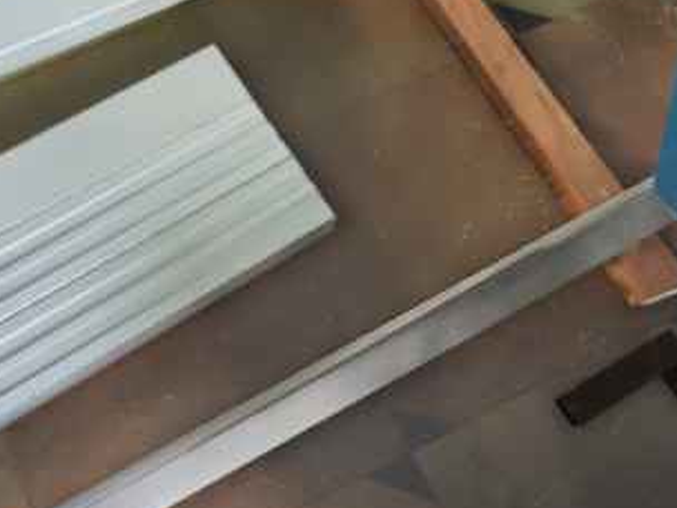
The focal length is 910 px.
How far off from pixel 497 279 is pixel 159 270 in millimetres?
289

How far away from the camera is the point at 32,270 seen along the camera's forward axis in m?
0.766

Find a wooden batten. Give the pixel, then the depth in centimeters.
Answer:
[571, 157], 86.9 centimeters

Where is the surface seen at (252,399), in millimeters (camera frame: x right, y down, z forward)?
(-75, 121, 773)

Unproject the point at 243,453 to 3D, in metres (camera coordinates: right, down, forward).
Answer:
(-0.080, 0.162, 0.757)

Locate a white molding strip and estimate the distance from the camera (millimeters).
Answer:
(85, 1), 853 millimeters

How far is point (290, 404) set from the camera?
762 mm

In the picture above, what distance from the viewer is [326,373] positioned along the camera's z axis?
30.25 inches

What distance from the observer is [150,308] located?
0.769 meters

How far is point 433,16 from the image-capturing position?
93.3 centimetres

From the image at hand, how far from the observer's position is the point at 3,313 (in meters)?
0.750

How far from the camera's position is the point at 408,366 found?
79.4 cm

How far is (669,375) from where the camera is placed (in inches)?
33.24

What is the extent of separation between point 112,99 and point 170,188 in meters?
0.106

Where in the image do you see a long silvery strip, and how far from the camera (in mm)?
[615, 217], 835 mm
